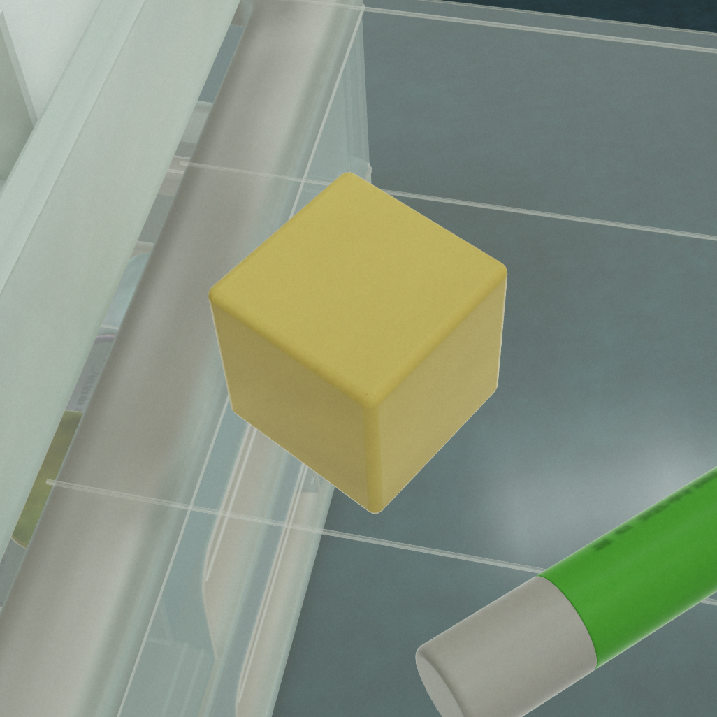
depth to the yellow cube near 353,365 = 190 mm.
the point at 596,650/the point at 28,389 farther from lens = The point at 596,650.
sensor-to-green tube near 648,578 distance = 188 mm.
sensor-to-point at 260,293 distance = 198 mm.
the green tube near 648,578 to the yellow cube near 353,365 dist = 52 mm.
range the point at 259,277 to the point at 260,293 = 3 mm.
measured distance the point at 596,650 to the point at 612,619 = 5 mm.
